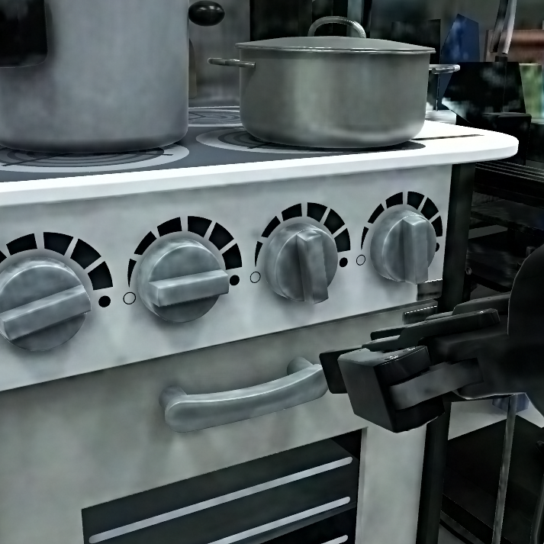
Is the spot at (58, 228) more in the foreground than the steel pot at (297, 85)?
Yes.
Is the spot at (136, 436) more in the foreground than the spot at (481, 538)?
Yes.
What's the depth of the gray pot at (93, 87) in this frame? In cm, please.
37.5 cm.
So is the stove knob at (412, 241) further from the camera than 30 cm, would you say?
Yes.
